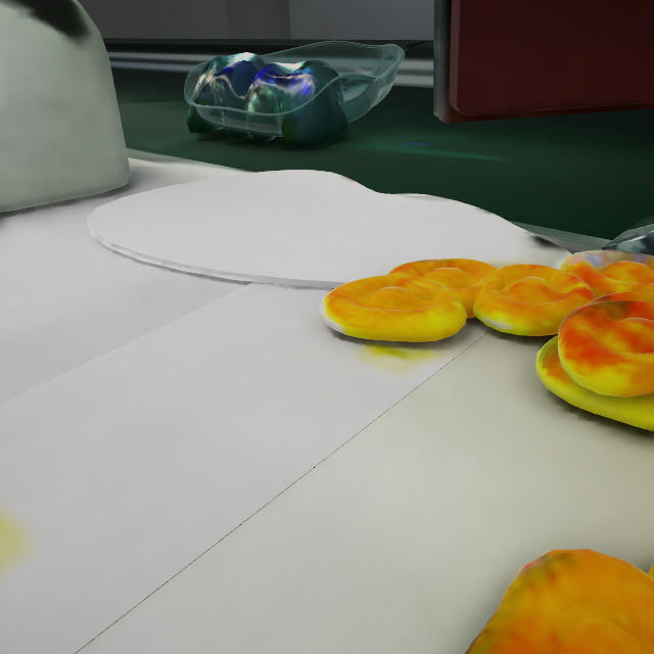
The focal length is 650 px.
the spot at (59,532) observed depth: 95 mm
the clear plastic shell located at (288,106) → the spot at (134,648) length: 292 mm
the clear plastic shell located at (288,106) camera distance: 329 mm
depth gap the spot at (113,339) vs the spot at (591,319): 33 mm
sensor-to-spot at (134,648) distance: 77 mm
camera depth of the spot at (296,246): 186 mm
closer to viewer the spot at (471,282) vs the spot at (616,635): the spot at (616,635)
